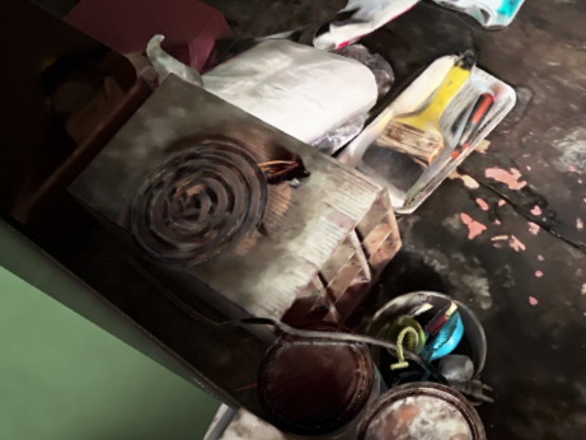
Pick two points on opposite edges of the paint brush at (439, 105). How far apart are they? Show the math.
Actual size ~ 18.1 cm
Opposite edges: (381, 176), (476, 61)
Size in pixels = sqrt((476 - 381)**2 + (176 - 61)**2) = 149 px
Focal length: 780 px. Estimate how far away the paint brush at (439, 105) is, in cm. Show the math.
Distance = focal length * actual size / size in pixels = 780 * 18.1 / 149 = 94.8 cm
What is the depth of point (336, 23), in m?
1.016
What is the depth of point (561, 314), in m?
0.822
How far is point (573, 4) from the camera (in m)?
0.986
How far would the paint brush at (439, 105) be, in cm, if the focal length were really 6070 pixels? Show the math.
Distance = focal length * actual size / size in pixels = 6070 * 18.1 / 149 = 737.4 cm
